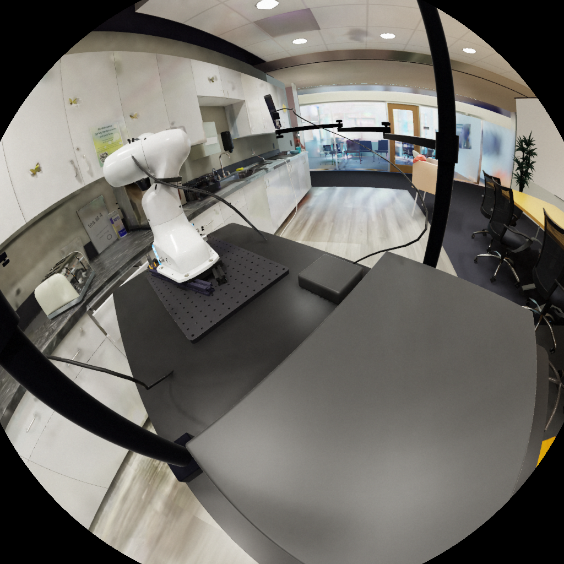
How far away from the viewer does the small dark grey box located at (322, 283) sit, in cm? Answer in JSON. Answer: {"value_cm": 45.6}
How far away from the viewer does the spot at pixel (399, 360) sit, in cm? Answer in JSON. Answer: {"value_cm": 23.0}
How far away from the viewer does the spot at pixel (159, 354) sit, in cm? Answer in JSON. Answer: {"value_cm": 40.5}
